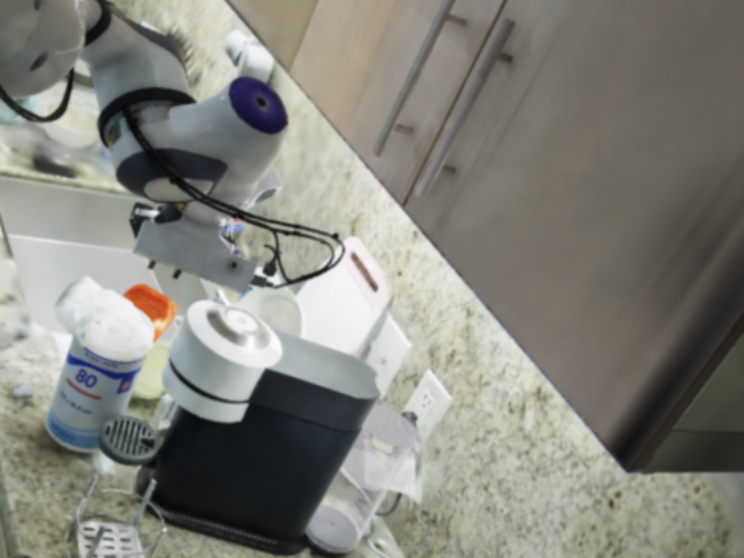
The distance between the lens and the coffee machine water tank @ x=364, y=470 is 137 cm.
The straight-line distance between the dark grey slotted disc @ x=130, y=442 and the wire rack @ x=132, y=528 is 13 cm.
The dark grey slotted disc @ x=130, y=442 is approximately 9 cm in width.
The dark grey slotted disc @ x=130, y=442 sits 140 cm from the camera.
